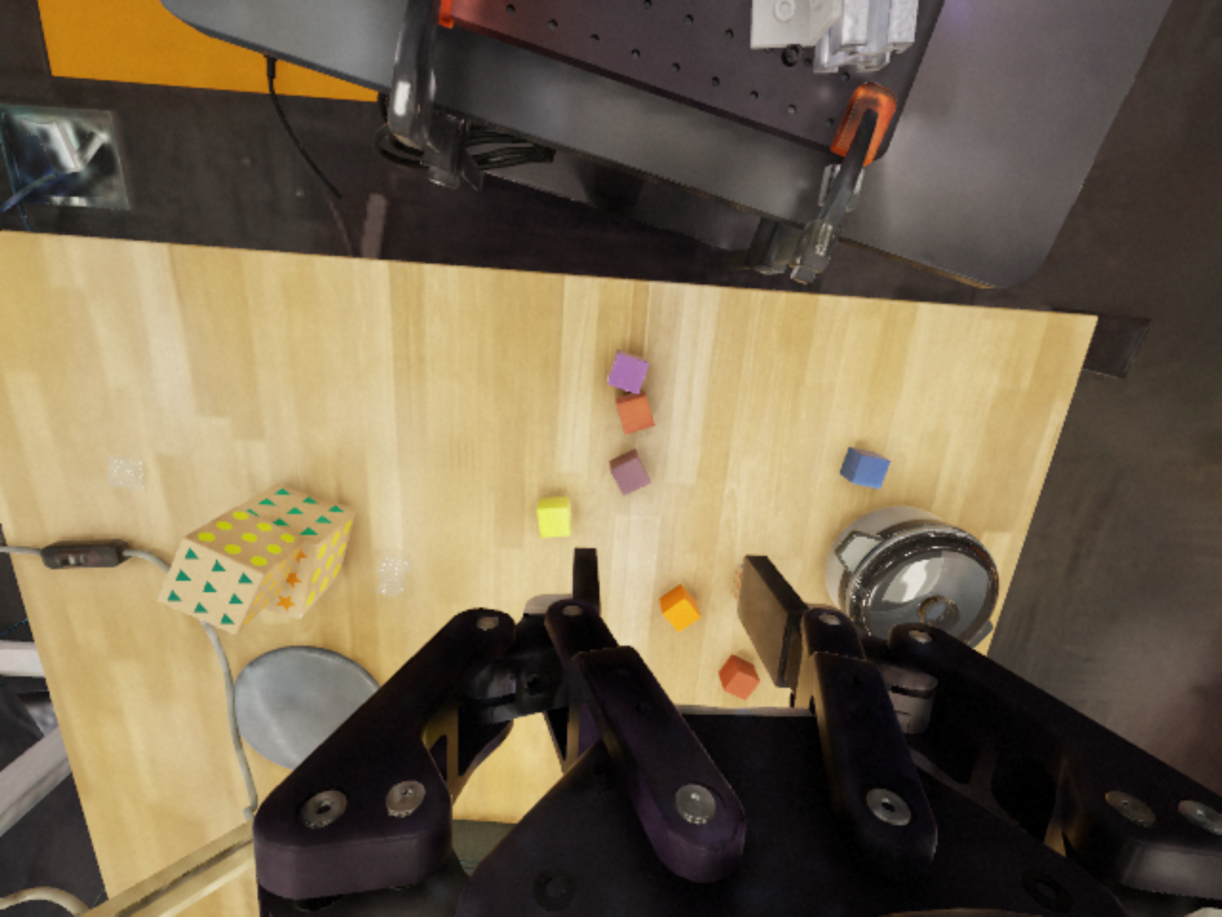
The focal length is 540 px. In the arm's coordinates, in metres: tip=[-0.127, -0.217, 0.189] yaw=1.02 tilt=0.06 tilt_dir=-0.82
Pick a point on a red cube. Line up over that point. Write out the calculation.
Red cube: pixel (632, 417)
Going straight down, the gripper lands at: (625, 407)
Gap right in the image ≈ 0.006 m
Gap up in the image ≈ -0.008 m
Image right, in the arm's axes = (cos(yaw), sin(yaw)) = (cos(1.02), sin(1.02)) = (0.523, 0.852)
Image up, in the arm's axes = (-sin(yaw), cos(yaw)) = (-0.852, 0.523)
Move = gap right × image right + gap up × image up = 0.006 × (0.523, 0.852) + (-0.008) × (-0.852, 0.523) = (0.010, 0.001) m
Goal = tip + move = (-0.127, -0.217) + (0.010, 0.001) = (-0.117, -0.216) m
Length of the move = √(0.010² + 0.001²) = 0.010 m
Lined up before moving (within 0.02 m)? 0.010 < 0.02, so yes
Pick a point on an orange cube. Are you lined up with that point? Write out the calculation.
Orange cube: pixel (676, 608)
Going straight down, the gripper lands at: (625, 407)
Gap right in the image ≈ 0.060 m
Gap up in the image ≈ -0.178 m
Image right, in the arm's axes = (cos(yaw), sin(yaw)) = (cos(1.02), sin(1.02)) = (0.523, 0.852)
Image up, in the arm's axes = (-sin(yaw), cos(yaw)) = (-0.852, 0.523)
Move = gap right × image right + gap up × image up = 0.060 × (0.523, 0.852) + (-0.178) × (-0.852, 0.523) = (0.183, -0.042) m
Goal = tip + move = (-0.127, -0.217) + (0.183, -0.042) = (0.056, -0.259) m
Length of the move = √(0.183² + (-0.042)²) = 0.188 m
Lined up (within 0.02 m)? 0.188 ≥ 0.02, so no
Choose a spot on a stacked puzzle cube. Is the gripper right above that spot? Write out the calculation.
Stacked puzzle cube: pixel (231, 562)
Going straight down, the gripper lands at: (625, 407)
Gap right in the image ≈ -0.251 m
Gap up in the image ≈ -0.098 m
Image right, in the arm's axes = (cos(yaw), sin(yaw)) = (cos(1.02), sin(1.02)) = (0.523, 0.852)
Image up, in the arm's axes = (-sin(yaw), cos(yaw)) = (-0.852, 0.523)
Move = gap right × image right + gap up × image up = -0.251 × (0.523, 0.852) + (-0.098) × (-0.852, 0.523) = (-0.048, -0.265) m
Goal = tip + move = (-0.127, -0.217) + (-0.048, -0.265) = (-0.175, -0.482) m
Length of the move = √((-0.048)² + (-0.265)²) = 0.269 m
Lined up (within 0.02 m)? 0.269 ≥ 0.02, so no
